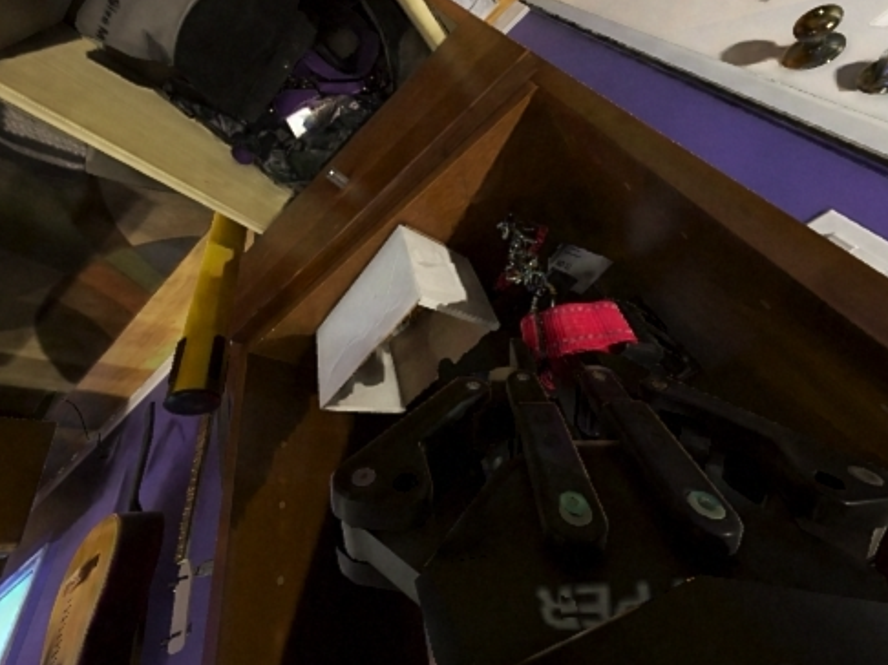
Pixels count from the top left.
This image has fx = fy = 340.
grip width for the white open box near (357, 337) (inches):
4.2
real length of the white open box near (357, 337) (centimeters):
17.1
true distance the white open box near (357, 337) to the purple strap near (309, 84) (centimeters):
37.3
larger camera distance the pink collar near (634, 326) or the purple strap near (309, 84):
purple strap
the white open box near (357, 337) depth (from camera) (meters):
0.267
